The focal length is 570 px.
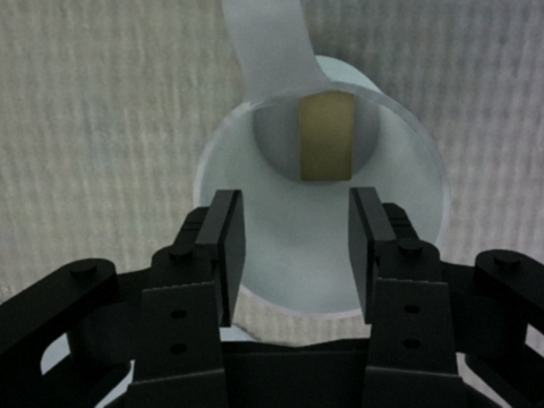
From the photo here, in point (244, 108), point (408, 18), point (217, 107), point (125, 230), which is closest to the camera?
point (244, 108)

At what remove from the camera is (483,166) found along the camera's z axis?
10.78 inches

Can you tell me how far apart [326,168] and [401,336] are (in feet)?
0.601

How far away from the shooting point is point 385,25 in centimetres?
25.2

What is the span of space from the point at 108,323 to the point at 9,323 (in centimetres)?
2.0

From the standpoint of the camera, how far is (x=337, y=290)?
19.7cm

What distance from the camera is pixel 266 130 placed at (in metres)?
0.270

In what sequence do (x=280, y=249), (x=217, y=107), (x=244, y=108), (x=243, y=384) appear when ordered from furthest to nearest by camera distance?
(x=217, y=107) > (x=280, y=249) > (x=244, y=108) > (x=243, y=384)

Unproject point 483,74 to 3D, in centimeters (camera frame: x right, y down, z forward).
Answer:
(9.8, -6.0, 25.7)

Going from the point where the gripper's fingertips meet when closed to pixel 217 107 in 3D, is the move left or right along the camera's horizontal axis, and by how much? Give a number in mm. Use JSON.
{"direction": "left", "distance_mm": 33}

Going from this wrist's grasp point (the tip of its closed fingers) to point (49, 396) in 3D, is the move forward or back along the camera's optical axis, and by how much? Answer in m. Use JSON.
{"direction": "back", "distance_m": 0.047}

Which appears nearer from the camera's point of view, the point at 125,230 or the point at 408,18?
the point at 408,18

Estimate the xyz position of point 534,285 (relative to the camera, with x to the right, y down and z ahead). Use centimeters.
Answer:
(4.8, 1.5, 10.2)

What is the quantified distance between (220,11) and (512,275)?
19.2cm

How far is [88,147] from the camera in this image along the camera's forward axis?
282 millimetres

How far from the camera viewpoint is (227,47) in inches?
10.22

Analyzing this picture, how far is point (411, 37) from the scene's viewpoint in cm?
25.3

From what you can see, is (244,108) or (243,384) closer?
(243,384)

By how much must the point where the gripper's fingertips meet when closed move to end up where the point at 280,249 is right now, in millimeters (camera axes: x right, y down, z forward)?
(-3, 11, 59)

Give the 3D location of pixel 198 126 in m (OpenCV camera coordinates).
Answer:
(-0.035, -0.037, 0.275)

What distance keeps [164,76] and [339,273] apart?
128 mm

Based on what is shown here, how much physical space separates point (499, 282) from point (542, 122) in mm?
190

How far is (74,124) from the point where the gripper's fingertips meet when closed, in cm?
16.4

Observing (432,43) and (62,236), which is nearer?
(432,43)

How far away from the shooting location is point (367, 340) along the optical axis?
0.302 ft

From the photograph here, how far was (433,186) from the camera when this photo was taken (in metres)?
0.178

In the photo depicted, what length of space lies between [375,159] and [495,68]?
0.226 ft
